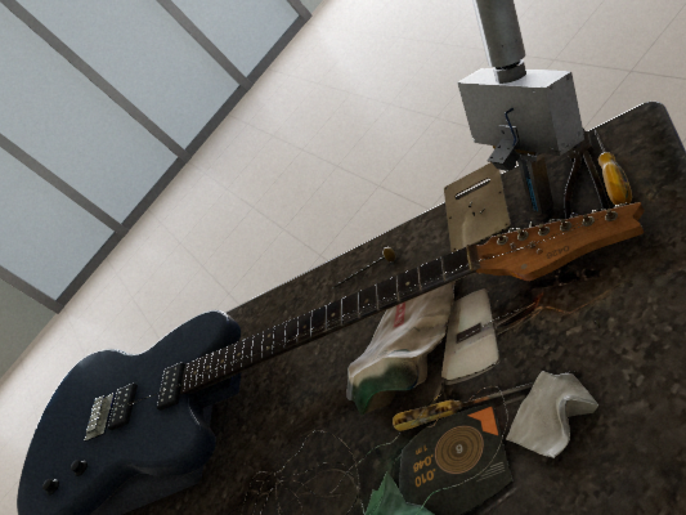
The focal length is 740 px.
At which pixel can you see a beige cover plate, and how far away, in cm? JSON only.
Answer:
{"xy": [488, 225], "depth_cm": 98.4}

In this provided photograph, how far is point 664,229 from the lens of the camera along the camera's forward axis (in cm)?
80.5

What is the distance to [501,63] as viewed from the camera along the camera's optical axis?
32.61 inches

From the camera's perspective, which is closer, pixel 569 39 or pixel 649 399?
pixel 649 399

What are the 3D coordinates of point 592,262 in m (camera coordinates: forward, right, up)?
(0.842, 0.287, -0.005)

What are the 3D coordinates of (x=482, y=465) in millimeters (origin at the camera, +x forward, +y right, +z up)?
(766, 145, -217)

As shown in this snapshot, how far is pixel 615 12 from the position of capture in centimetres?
235.1

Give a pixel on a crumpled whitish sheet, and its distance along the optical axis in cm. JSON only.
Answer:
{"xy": [533, 426], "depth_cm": 74.9}

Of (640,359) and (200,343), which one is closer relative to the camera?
(640,359)

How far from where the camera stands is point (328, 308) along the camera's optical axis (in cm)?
97.0

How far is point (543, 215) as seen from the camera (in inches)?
36.77

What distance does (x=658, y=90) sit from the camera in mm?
2029

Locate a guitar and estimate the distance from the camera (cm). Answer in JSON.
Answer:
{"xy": [153, 388], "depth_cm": 109.8}

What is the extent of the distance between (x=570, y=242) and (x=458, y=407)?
224 mm

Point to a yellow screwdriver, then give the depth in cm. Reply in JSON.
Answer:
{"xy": [402, 420], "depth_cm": 85.7}

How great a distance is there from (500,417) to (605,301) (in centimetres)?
17.1

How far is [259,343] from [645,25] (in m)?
1.796

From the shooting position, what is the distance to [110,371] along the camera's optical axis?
1.193m

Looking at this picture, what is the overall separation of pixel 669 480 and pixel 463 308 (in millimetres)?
335

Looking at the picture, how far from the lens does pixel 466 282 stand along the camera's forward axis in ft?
3.122

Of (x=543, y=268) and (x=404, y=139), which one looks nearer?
(x=543, y=268)
